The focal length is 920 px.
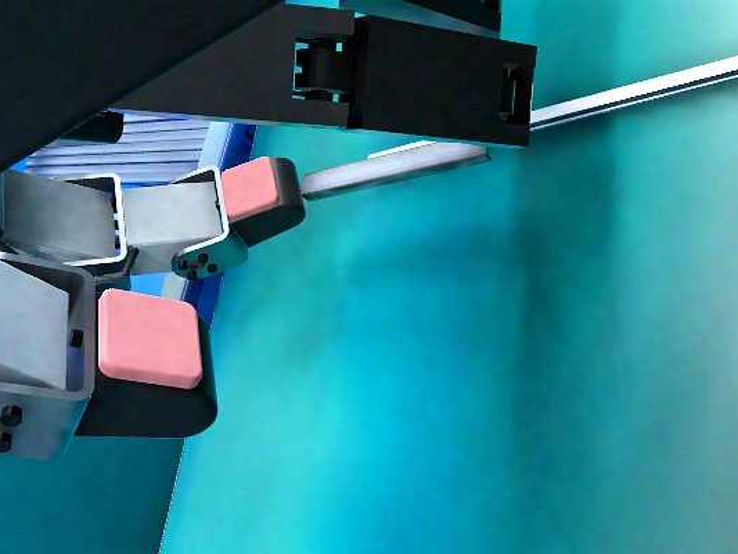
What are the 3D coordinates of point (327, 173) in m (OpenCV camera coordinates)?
(-0.015, -0.038, 0.342)

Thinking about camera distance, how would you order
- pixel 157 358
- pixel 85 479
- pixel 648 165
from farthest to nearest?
pixel 85 479 → pixel 648 165 → pixel 157 358

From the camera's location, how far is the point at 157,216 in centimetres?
34.3

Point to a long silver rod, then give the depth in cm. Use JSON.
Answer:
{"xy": [179, 157], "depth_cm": 69.0}

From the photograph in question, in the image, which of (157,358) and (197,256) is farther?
(197,256)

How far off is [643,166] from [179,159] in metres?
0.452

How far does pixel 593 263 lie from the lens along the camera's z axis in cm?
30.3

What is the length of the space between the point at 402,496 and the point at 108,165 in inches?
19.98

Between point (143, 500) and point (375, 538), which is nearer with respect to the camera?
point (375, 538)

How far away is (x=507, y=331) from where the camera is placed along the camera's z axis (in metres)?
0.313

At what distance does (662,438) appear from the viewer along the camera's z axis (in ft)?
0.888

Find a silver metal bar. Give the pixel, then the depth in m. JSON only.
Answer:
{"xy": [441, 158], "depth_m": 0.313}

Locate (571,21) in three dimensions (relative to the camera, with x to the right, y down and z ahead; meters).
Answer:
(0.076, -0.096, 0.344)

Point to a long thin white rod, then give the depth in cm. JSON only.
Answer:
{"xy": [695, 81], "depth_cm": 30.0}

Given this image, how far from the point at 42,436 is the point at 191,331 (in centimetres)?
3.6

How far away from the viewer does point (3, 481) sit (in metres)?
1.598

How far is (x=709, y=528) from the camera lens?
0.255 metres

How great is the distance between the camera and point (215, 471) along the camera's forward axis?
14.39 inches

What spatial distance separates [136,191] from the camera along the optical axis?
348 mm

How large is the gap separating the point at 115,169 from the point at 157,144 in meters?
0.046
